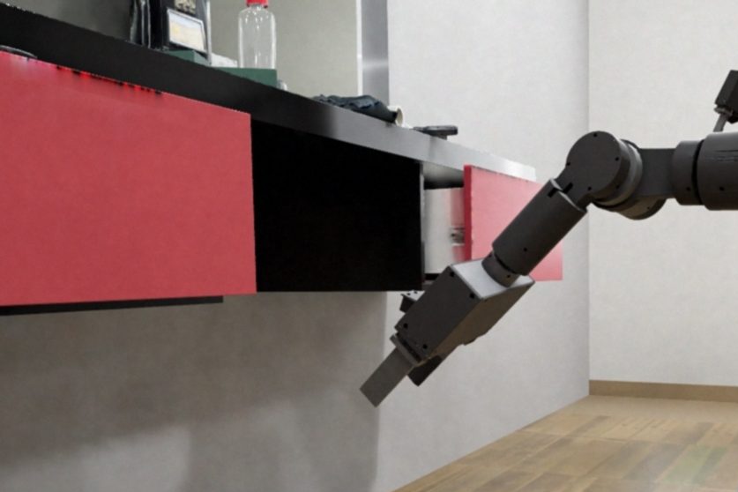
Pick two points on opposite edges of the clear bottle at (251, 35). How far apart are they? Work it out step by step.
Physical size ≈ 7.0 cm
Endpoints: (238, 35), (275, 35)
Size in pixels = 275 - 238 = 37 px
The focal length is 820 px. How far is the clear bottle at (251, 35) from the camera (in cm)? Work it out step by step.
Depth = focal length * physical size / size in pixels = 820 * 7.0 / 37 = 155.1 cm
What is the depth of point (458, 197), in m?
1.670
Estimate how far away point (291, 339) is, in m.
2.013
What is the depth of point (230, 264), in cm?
106.7
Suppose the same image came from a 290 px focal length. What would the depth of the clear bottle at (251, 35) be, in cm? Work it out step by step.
Depth = focal length * physical size / size in pixels = 290 * 7.0 / 37 = 54.9 cm
